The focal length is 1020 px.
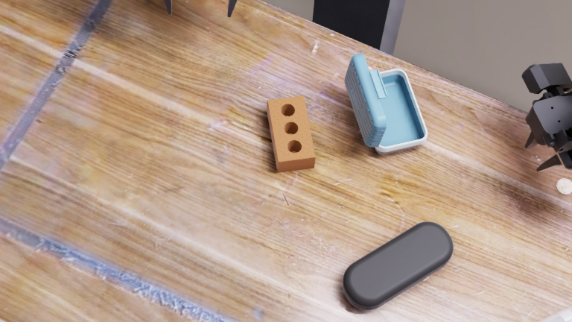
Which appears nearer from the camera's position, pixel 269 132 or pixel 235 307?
pixel 235 307

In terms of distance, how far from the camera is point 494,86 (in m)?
2.500

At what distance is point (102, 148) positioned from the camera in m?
1.425

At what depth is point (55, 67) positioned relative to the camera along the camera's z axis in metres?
1.480

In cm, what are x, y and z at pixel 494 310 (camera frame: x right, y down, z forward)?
(27.4, 19.6, 134.0)

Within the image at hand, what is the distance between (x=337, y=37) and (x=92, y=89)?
0.368m

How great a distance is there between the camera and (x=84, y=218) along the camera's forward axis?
4.521 ft

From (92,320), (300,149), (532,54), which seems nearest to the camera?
(92,320)

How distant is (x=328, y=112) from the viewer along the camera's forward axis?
146.2cm

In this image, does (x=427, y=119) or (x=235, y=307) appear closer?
(x=235, y=307)

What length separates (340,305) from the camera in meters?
1.336

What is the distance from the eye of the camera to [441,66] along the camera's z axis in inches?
99.20

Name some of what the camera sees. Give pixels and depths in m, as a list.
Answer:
- brown brick [291, 128]: 1.431 m
- black glasses case [427, 241]: 1.343 m
- light blue hinged box [388, 103]: 1.468 m

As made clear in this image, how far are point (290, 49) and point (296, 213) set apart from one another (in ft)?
0.862

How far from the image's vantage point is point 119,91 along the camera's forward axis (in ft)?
4.811

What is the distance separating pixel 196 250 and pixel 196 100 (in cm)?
23.1

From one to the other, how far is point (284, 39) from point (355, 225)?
0.311 m

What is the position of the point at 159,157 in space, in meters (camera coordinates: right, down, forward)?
(-0.176, -0.005, 1.422)
